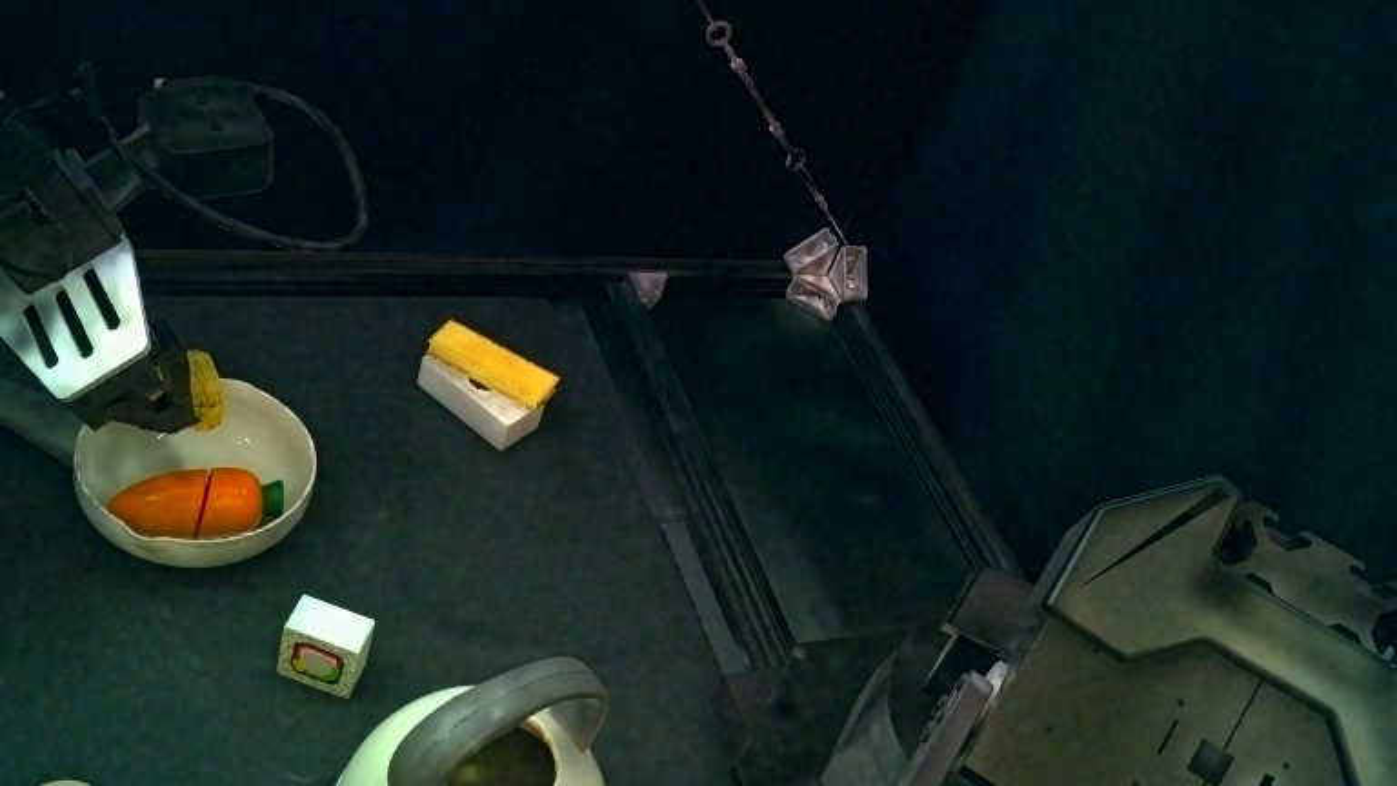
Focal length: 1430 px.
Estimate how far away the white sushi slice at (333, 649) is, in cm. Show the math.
Real size: about 4.3 cm
Edge pixels: (283, 631), (365, 661)
Size in pixels = sqrt((365 - 283)^2 + (661 - 631)^2) = 87 px
Depth = focal length * real size / size in pixels = 1430 * 4.3 / 87 = 70.7 cm
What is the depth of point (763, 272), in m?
1.004
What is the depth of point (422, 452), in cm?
80.9
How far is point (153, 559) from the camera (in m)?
0.684
